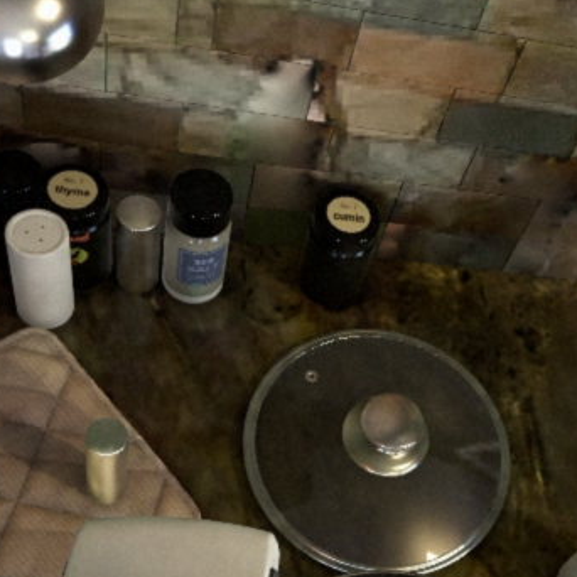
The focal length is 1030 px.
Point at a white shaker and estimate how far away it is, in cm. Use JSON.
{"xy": [51, 267], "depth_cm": 66.2}
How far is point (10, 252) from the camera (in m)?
0.651
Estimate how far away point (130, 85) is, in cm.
65.2
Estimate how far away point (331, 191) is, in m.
0.737
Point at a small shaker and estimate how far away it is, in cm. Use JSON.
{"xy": [135, 253], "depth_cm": 71.2}
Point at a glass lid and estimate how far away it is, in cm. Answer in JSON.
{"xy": [399, 459], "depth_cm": 70.5}
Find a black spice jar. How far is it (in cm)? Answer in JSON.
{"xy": [56, 194], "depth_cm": 67.4}
